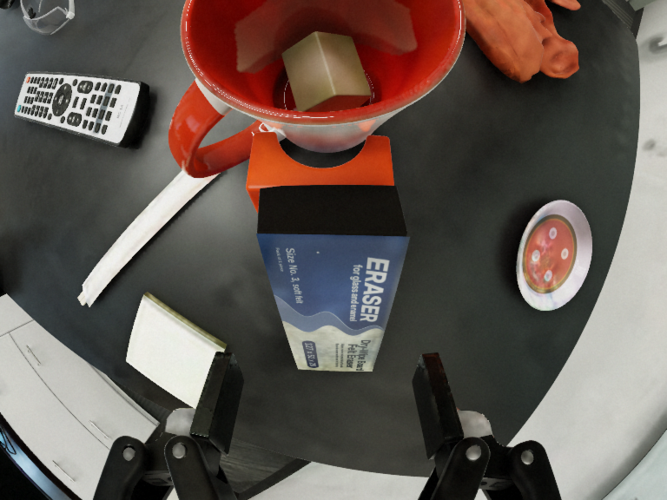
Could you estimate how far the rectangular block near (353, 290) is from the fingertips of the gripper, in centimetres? 2.9 centimetres.
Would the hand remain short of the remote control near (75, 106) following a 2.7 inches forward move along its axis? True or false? True.
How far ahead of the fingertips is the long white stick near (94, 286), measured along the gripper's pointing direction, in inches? 2.6 inches.
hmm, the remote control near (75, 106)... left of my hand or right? Left.
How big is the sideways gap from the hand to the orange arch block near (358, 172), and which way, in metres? 0.013 metres right.
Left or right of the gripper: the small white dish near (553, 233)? Right.
